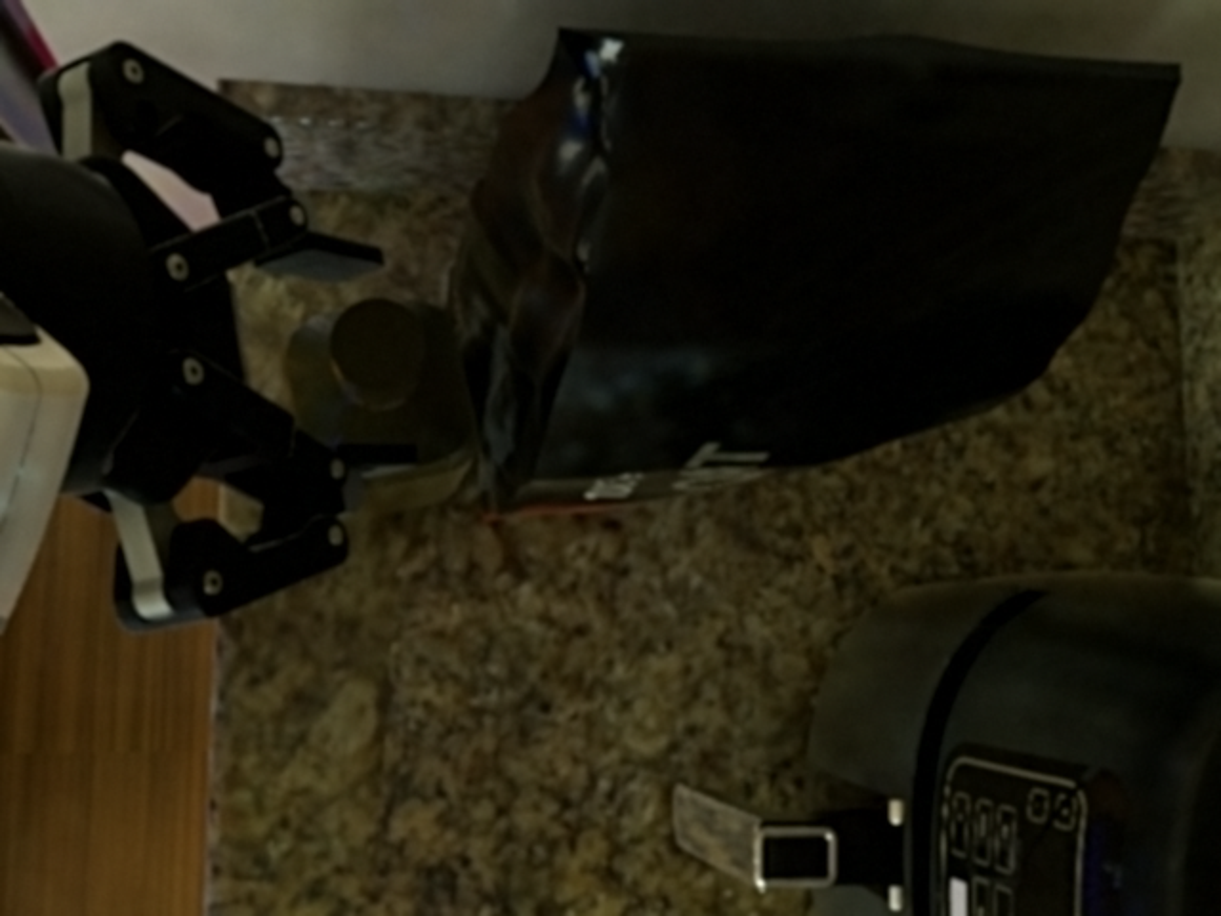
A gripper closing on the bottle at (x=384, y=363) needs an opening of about 0.032 meters.
